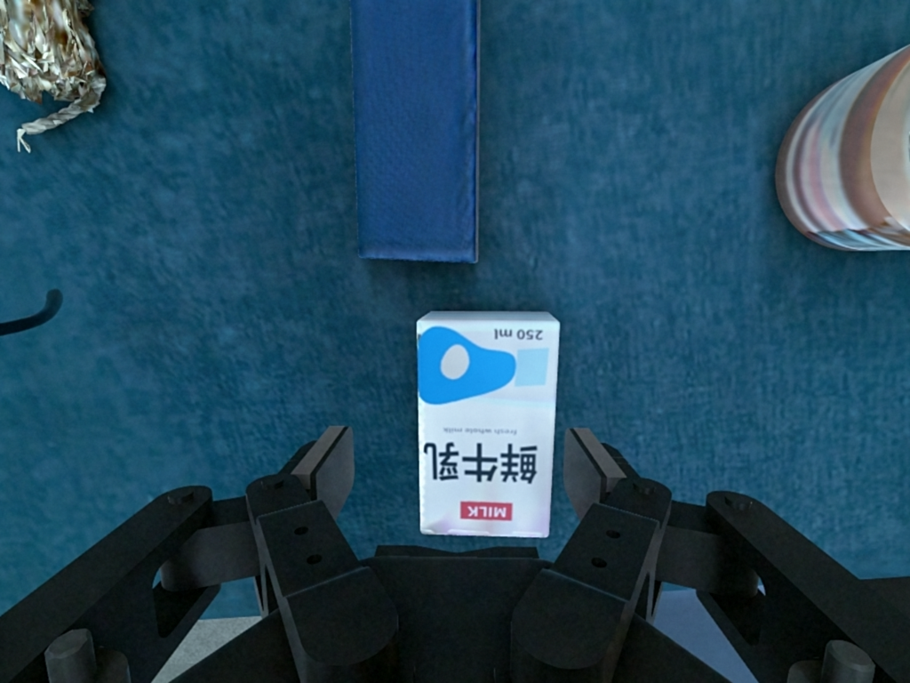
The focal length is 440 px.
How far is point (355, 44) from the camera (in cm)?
18.4
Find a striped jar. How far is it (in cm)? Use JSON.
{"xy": [818, 149], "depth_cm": 18.4}
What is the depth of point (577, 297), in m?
0.23
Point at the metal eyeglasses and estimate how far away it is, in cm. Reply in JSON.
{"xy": [37, 317], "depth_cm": 12.1}
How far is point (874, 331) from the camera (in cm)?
22.0
